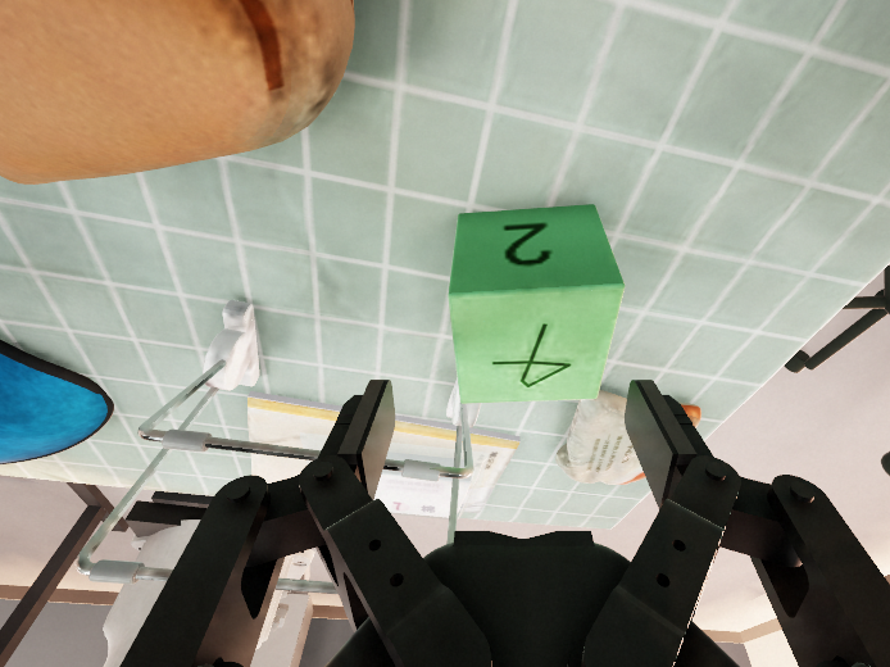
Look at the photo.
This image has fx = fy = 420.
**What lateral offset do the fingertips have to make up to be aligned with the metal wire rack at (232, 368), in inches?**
6.1 in left

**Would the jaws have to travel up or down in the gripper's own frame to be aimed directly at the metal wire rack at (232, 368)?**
down

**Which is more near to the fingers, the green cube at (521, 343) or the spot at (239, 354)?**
the green cube

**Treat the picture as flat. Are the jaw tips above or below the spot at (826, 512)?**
above

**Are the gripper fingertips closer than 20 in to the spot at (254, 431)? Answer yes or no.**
yes

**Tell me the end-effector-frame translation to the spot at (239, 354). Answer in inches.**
6.0 in left, 1.4 in down, 3.1 in forward

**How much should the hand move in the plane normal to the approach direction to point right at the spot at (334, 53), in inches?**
2.1 in left, 4.4 in up

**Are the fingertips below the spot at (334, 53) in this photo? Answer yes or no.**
yes

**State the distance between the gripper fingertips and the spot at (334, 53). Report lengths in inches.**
around 4.9 in

